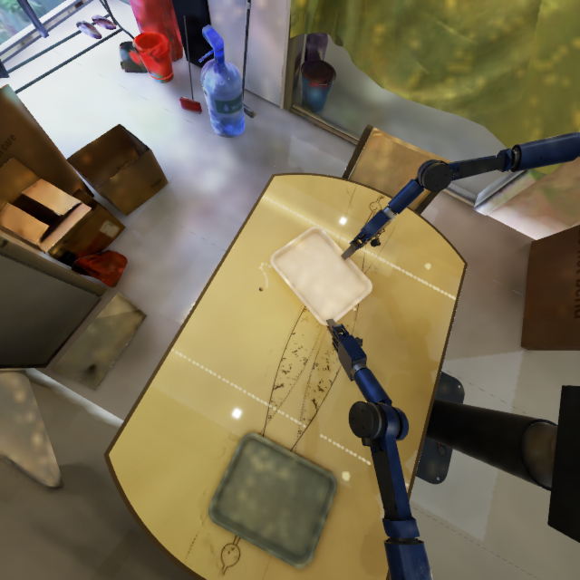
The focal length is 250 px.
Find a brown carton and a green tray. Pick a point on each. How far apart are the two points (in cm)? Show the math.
Brown carton: pixel (85, 237), depth ≈ 146.0 cm
Green tray: pixel (272, 478), depth ≈ 71.7 cm
Difference across the image ≈ 140.0 cm
Depth difference = 146.0 − 71.7 = 74.3 cm
Straight-line distance = √(difference across the image² + depth difference²) = √(140.0² + 74.3²) = 158.5 cm
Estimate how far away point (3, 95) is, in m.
1.175
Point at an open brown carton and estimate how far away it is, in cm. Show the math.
Position in the image: (109, 170)
Edge pixels: (96, 191), (145, 144)
Apparent size = √((145 − 96)² + (191 − 144)²) = 68 px
Actual size ≈ 42.0 cm
Depth = focal length × actual size ÷ apparent size = 250 × 42.0 ÷ 68 = 154.4 cm
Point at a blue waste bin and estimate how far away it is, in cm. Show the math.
Position in the image: (311, 92)
Edge pixels: (302, 86), (331, 86)
Apparent size = 331 − 302 = 29 px
Actual size ≈ 23.0 cm
Depth = focal length × actual size ÷ apparent size = 250 × 23.0 ÷ 29 = 198.3 cm
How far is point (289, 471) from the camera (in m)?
0.727
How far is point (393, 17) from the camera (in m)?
1.363
